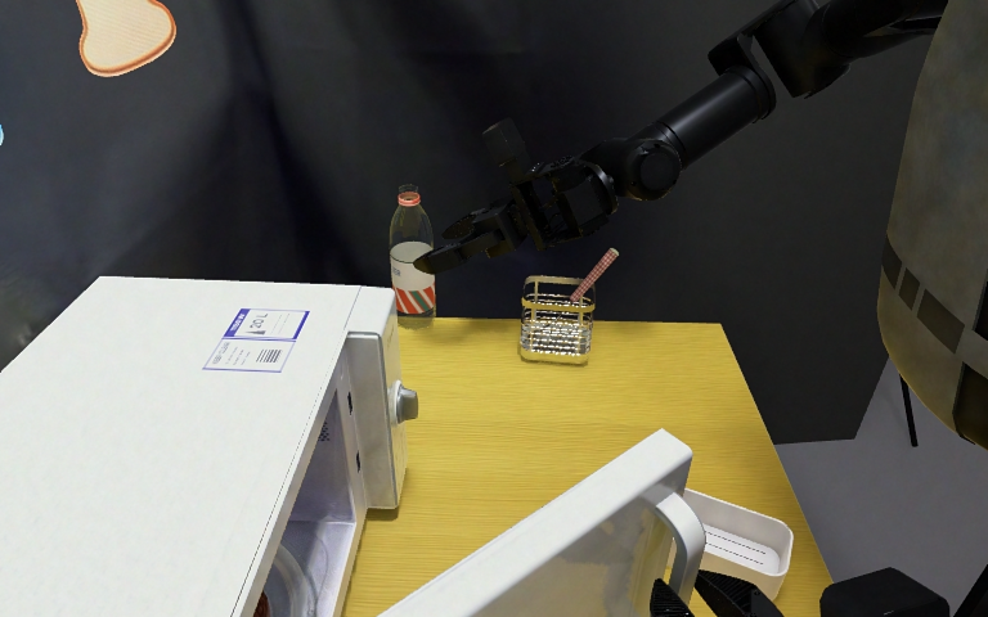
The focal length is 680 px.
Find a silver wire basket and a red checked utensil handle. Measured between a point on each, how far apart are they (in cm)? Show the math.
Silver wire basket: at (560, 343), depth ≈ 99.3 cm
Red checked utensil handle: at (607, 259), depth ≈ 95.6 cm
Difference in the image plane ≈ 13.8 cm
Depth difference = 99.3 - 95.6 = 3.7 cm
Straight-line distance = √(difference in the image plane² + depth difference²) = √(13.8² + 3.7²) = 14.3 cm
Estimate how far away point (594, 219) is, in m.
0.857
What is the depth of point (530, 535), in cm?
42.6
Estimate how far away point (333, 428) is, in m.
0.613
